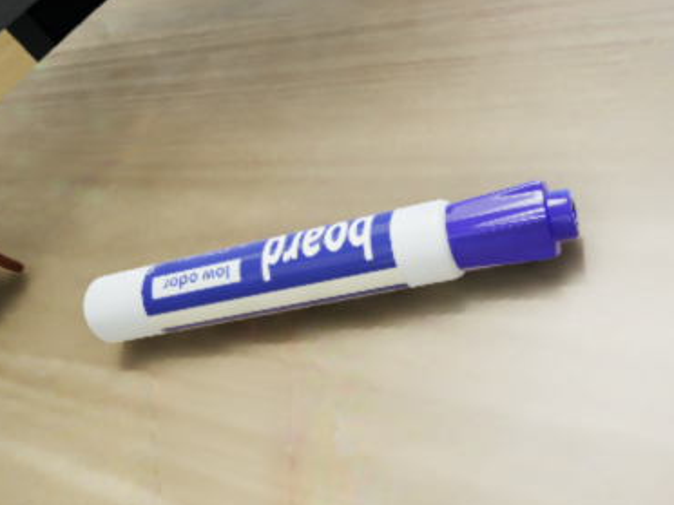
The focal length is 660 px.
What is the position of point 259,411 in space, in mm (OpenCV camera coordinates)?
(-16, 35, 147)

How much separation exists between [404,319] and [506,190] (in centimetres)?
3.6

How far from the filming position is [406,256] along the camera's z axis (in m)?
0.135

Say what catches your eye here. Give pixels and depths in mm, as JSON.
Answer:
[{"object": "blue marker", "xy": [359, 254], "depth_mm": 140}]

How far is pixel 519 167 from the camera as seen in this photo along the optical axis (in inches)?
6.11

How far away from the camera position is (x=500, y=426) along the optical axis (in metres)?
0.118

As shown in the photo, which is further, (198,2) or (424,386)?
(198,2)

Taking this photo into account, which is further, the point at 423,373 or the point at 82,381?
the point at 82,381

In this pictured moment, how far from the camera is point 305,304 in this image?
15.2 cm

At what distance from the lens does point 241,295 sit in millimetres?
153

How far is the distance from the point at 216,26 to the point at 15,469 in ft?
0.619

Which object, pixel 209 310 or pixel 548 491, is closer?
pixel 548 491

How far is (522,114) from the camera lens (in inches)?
6.53

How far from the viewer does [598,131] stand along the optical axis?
150 millimetres

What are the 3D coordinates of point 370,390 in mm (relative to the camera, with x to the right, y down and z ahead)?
(7, 29, 137)

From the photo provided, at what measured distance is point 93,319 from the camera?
171 mm

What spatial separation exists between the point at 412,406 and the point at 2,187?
0.214 metres

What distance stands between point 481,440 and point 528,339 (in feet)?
0.072
